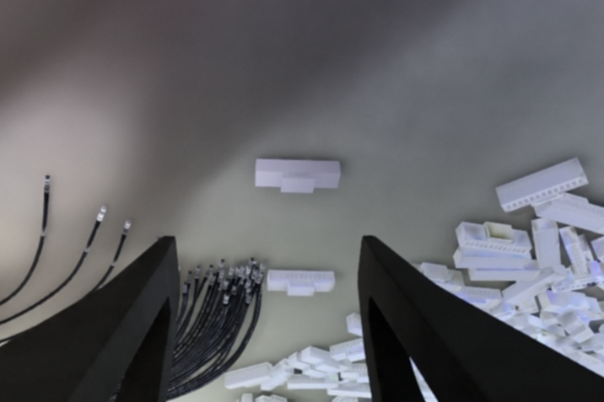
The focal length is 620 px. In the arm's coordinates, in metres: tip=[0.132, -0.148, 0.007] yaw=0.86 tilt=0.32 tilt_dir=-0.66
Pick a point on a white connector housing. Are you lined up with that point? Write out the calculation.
White connector housing: at (278, 174)
Where the gripper would land: (263, 84)
Gap right in the image ~ 0.005 m
Gap up in the image ~ -0.034 m
Image right, in the arm's axes = (cos(yaw), sin(yaw)) = (cos(0.86), sin(0.86)) = (0.652, 0.758)
Image up, in the arm's axes = (-sin(yaw), cos(yaw)) = (-0.758, 0.652)
Move = gap right * image right + gap up * image up = 0.005 * (0.652, 0.758) + (-0.034) * (-0.758, 0.652) = (0.029, -0.018) m
Goal = tip + move = (0.132, -0.148) + (0.029, -0.018) = (0.161, -0.166) m
Length of the move = sqrt(0.029**2 + (-0.018)**2) = 0.034 m
Lined up (within 0.02 m)? 0.034 >= 0.02, so no
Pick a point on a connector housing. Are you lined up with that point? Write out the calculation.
Connector housing: at (572, 205)
Where the gripper would land: (263, 84)
Gap right in the image ~ 0.110 m
Gap up in the image ~ -0.053 m
Image right, in the arm's axes = (cos(yaw), sin(yaw)) = (cos(0.86), sin(0.86)) = (0.652, 0.758)
Image up, in the arm's axes = (-sin(yaw), cos(yaw)) = (-0.758, 0.652)
Move = gap right * image right + gap up * image up = 0.110 * (0.652, 0.758) + (-0.053) * (-0.758, 0.652) = (0.112, 0.049) m
Goal = tip + move = (0.132, -0.148) + (0.112, 0.049) = (0.244, -0.099) m
Length of the move = sqrt(0.112**2 + 0.049**2) = 0.122 m
Lined up (within 0.02 m)? 0.122 >= 0.02, so no
